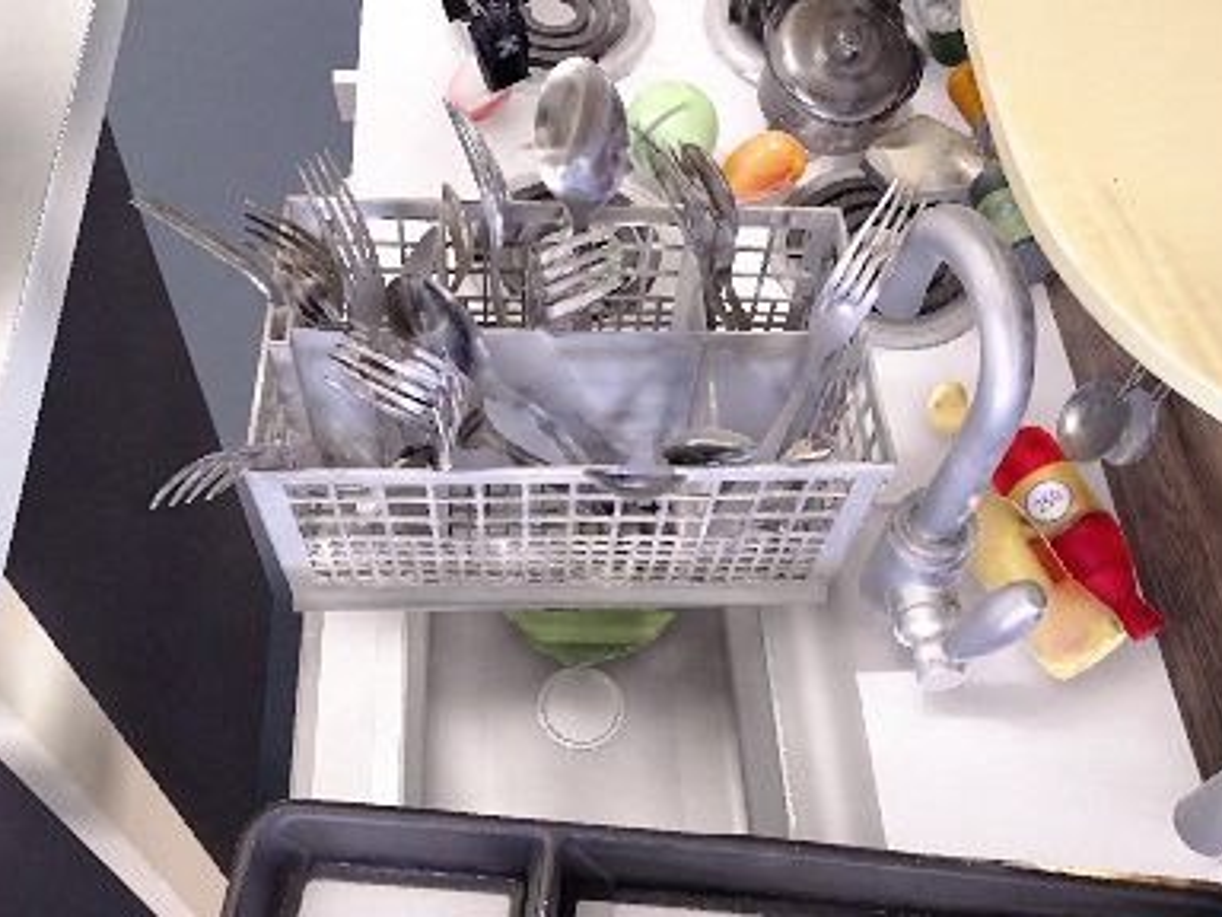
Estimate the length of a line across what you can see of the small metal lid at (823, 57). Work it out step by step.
Actual size ≈ 8.0 cm
Edges: (770, 57), (913, 57)
Size in pixels = 913 - 770 = 143 px
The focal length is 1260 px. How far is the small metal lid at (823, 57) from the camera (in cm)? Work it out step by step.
Distance from the camera = focal length * actual size / size in pixels = 1260 * 8.0 / 143 = 70.5 cm
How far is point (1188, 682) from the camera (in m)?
0.549
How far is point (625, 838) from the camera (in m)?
0.467
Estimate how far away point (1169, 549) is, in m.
0.562
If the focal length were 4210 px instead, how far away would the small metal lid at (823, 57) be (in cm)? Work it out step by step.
Distance from the camera = focal length * actual size / size in pixels = 4210 * 8.0 / 143 = 235.5 cm
